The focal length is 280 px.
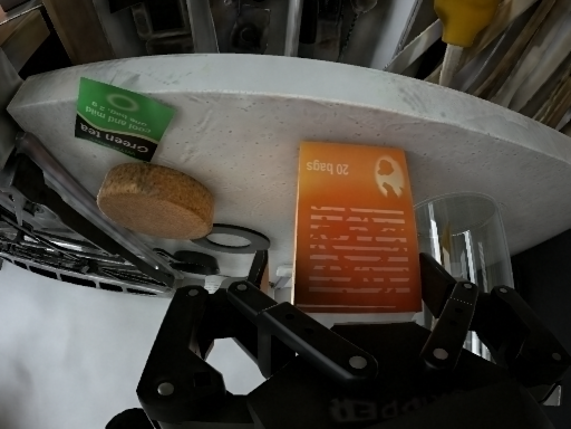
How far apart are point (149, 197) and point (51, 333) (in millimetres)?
823

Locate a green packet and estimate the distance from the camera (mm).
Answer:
(103, 104), 142 mm

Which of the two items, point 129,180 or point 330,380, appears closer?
point 330,380

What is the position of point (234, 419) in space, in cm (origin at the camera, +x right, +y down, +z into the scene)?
(-1.3, 5.4, 6.0)

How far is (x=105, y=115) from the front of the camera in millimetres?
151

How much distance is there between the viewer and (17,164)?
0.166 m

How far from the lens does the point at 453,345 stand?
0.069m

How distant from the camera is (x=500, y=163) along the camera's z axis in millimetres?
179

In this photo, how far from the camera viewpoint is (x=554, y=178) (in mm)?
181

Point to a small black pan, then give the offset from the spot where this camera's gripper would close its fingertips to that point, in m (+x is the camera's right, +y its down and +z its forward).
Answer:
(178, 259), offset (-0.204, 0.046, 0.261)

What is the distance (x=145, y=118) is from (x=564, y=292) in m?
0.566

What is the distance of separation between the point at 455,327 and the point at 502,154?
164mm

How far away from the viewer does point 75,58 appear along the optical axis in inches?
7.03

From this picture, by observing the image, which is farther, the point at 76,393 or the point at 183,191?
the point at 76,393

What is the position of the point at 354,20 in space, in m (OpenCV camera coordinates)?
(0.066, -0.186, 0.225)

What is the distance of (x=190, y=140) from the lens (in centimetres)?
18.6

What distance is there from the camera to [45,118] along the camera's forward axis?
15.4 cm

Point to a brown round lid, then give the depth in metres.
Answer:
[162, 215], 0.236 metres

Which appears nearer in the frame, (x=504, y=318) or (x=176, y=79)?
(x=504, y=318)

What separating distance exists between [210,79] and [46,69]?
0.197 m
